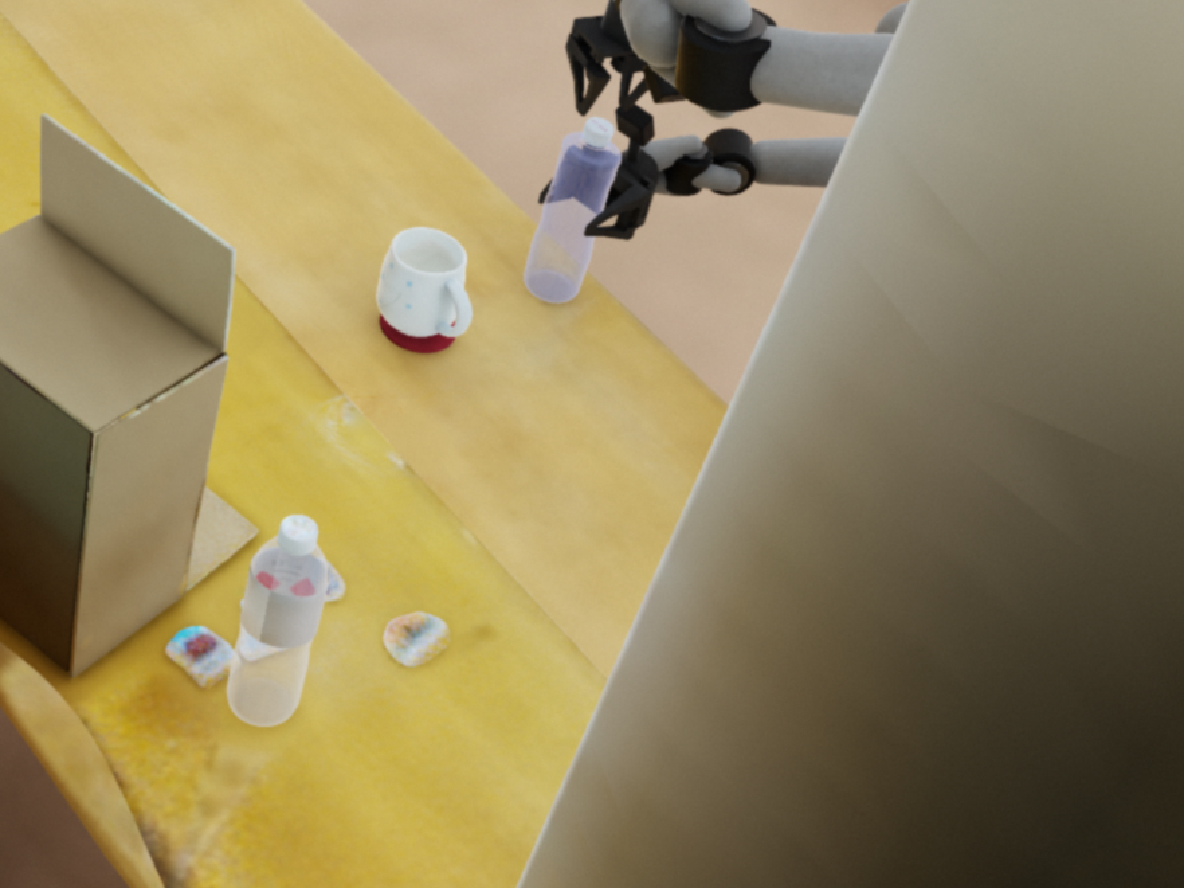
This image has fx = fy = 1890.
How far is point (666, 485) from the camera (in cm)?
206.1
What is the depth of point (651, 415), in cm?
213.6
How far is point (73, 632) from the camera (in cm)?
159.6
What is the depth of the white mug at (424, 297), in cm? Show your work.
Actual size ~ 12.2 cm
Opposite edges: (424, 227), (424, 337)
Size in the image = 337 - 227 = 110 px
Distance = focal length * actual size / size in the image = 1890 * 12.2 / 110 = 209.6 cm
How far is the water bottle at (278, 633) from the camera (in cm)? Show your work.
Actual size ~ 6.2 cm
Opposite edges: (240, 624), (312, 641)
Size in the image = sqrt((312 - 240)**2 + (641 - 624)**2) = 74 px
Distance = focal length * actual size / size in the image = 1890 * 6.2 / 74 = 158.4 cm
